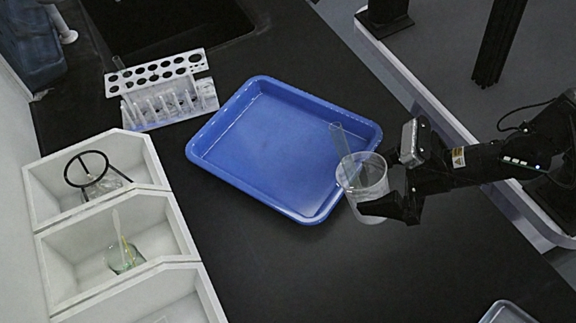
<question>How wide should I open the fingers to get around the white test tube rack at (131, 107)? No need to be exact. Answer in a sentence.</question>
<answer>To fit around the white test tube rack at (131, 107), the fingers should spread 14 centimetres.</answer>
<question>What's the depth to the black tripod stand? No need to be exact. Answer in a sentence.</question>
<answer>Looking through the camera, the black tripod stand is about 84 centimetres away.</answer>
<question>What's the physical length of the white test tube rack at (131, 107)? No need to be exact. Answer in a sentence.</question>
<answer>Taking its longest dimension, the white test tube rack at (131, 107) measures about 22 centimetres.</answer>
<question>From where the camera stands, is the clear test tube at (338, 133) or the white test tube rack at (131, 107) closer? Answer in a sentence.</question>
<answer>Of the two, the clear test tube at (338, 133) and the white test tube rack at (131, 107), the one nearest the camera is the clear test tube.</answer>
